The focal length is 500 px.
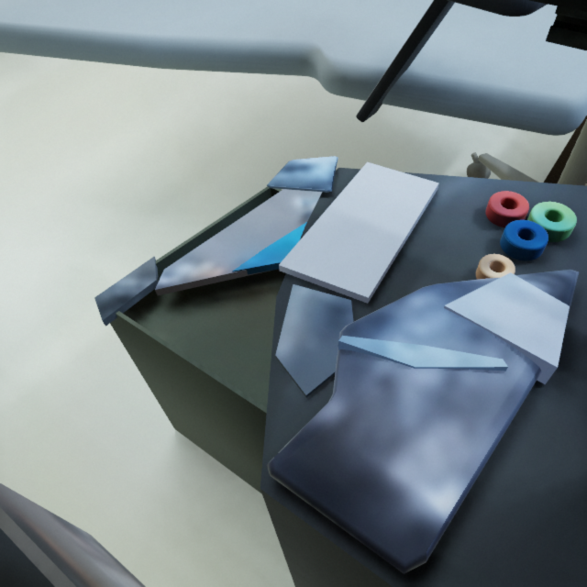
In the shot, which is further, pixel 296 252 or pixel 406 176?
pixel 406 176

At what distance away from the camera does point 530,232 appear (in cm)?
42.9

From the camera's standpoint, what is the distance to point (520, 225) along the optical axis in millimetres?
430

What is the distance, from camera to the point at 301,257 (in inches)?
17.09

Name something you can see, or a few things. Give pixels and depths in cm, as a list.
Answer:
- long board (378, 218): 45.8 cm
- blue ring (526, 246): 41.5 cm
- red ring (511, 204): 45.8 cm
- light green ring (562, 218): 43.5 cm

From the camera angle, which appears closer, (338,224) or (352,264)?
(352,264)

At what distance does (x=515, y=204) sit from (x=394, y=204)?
0.11m

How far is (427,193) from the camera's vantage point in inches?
18.70

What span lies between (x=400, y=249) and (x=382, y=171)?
3.99 inches

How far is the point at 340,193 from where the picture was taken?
0.48 meters

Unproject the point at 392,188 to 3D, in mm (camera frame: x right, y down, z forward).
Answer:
(95, -101, 482)

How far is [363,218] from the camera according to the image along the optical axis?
45.9cm

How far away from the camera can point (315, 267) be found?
0.43m

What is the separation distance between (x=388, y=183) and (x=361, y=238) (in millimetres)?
79

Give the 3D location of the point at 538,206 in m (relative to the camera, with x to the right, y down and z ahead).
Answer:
(0.218, -0.077, 0.444)

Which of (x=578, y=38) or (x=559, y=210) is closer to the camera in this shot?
(x=578, y=38)

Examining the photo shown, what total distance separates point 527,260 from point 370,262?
13.4 cm

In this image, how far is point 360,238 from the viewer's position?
0.44 m
